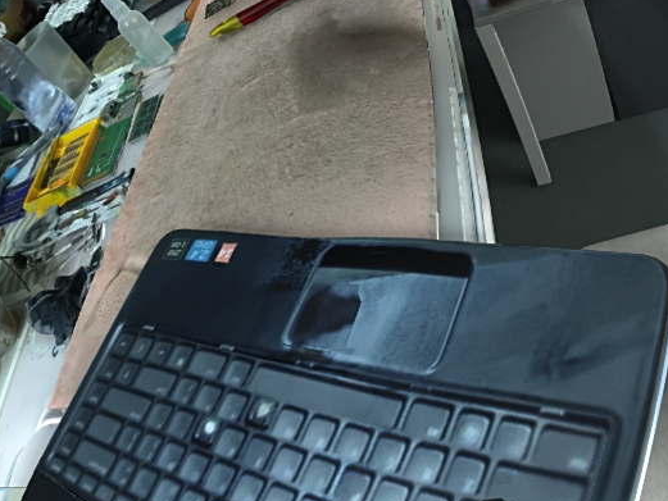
whats closer to the camera the spot at 548,454 or the spot at 251,146 spot at 548,454
Checking: how far is the spot at 637,399 from my camera right now? Use inches. Leave out the unit. 9.1
Can you tell how far the spot at 564,312 is from the camera? Use inches. Leave out the unit. 10.6
Checking: how far is the spot at 464,219 from my camera right now? Use inches. Leave out the unit. 14.4
So how far away from us is the spot at 23,228 in this picture? Use inches. Leave out the unit. 25.0
Let me know whether the spot at 414,96 is farther from the camera than 11 inches. Return a boolean. true
